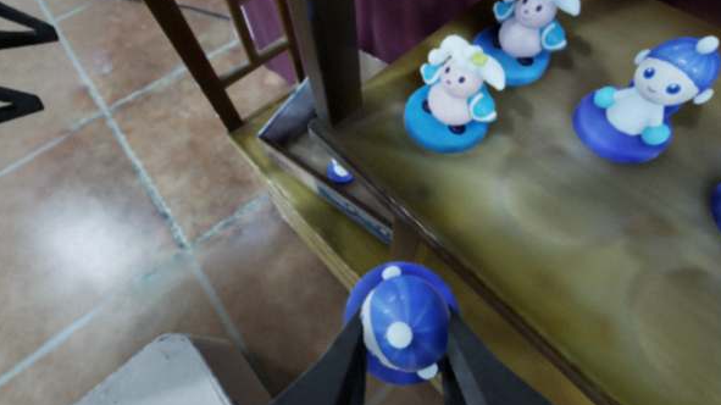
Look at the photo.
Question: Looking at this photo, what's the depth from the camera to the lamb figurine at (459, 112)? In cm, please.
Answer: around 15.9 cm

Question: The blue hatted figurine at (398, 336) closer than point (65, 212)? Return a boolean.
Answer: true

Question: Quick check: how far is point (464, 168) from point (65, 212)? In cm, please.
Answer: around 116.5 cm

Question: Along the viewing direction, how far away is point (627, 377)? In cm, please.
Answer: around 12.6 cm

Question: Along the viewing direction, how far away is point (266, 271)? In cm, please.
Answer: around 83.5 cm

